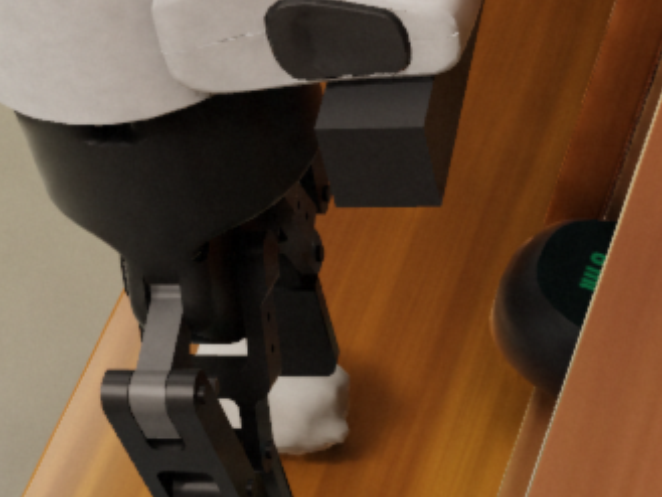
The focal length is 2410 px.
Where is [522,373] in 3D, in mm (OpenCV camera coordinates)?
(70, 46, 880)

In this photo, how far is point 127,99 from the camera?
54.7 cm

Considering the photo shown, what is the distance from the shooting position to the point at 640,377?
468mm

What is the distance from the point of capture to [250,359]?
2.061 ft

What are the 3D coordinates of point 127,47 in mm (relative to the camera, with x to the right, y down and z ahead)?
(-45, -45, 537)

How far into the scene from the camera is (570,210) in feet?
2.983

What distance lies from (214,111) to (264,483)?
13.5 centimetres

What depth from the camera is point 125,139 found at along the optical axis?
56.8 cm

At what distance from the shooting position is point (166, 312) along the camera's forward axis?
1.972 ft

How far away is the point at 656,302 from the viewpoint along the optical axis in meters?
0.479

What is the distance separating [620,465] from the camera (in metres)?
0.455

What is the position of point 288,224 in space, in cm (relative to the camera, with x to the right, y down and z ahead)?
(-1.1, -0.7, 65.4)

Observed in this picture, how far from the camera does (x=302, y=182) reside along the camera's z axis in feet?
2.270
